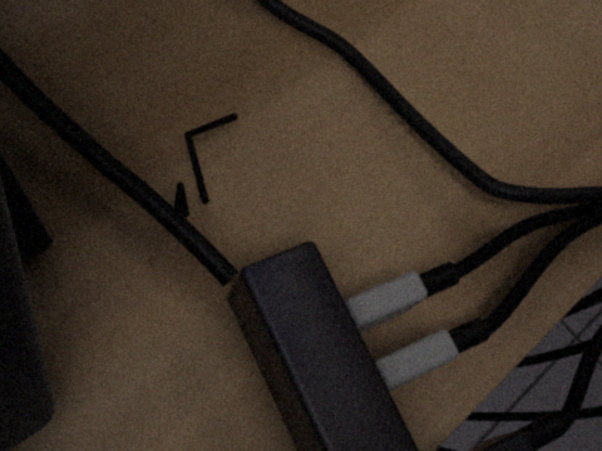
Input: What's farther from the viewpoint: the usb hub near [305, 371] or the spot at [287, 244]? Format: JSON
Output: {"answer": "spot at [287, 244]"}
Input: ok so the spot at [524, 109] and the usb cables near [497, 318], which one is further away from the camera in this shot
Format: JSON
Output: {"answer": "spot at [524, 109]"}
Input: Give me the range from the camera to the spot at [592, 99]. In cm, please. Format: JSON
Output: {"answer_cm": 23.1}
